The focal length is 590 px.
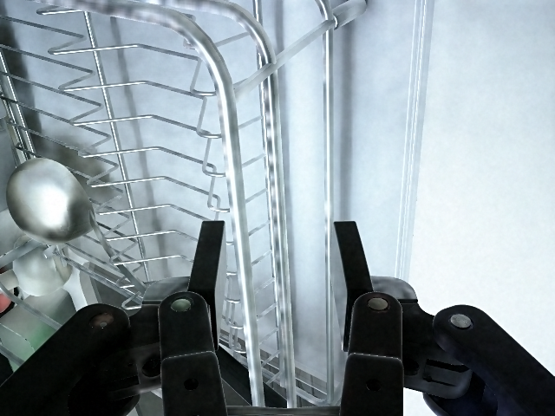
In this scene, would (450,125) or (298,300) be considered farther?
(298,300)

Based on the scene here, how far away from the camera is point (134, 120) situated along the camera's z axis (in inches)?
17.48

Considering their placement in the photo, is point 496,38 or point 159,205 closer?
point 496,38

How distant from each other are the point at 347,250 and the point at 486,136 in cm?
15.2

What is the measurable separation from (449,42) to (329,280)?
0.156m

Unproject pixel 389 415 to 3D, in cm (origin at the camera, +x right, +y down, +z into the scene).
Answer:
(2.1, 3.8, 10.8)

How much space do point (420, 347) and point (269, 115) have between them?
0.127 metres

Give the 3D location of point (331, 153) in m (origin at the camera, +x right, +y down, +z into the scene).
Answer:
(0.028, -0.028, 0.306)

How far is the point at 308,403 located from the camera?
0.939 metres

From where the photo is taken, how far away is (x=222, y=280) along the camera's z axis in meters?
0.174

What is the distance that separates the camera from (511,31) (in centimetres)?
25.5

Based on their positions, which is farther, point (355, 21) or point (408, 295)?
point (355, 21)

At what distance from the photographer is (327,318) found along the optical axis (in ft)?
1.239

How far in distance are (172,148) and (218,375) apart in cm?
33.3

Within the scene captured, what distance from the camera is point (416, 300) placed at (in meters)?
0.153

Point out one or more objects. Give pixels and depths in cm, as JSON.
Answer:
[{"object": "silver wire dish rack", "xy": [271, 120], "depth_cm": 23.9}, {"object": "ladle", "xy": [47, 206], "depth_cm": 46.7}]

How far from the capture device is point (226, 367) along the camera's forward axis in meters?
0.403

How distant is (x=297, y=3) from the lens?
30.9 centimetres
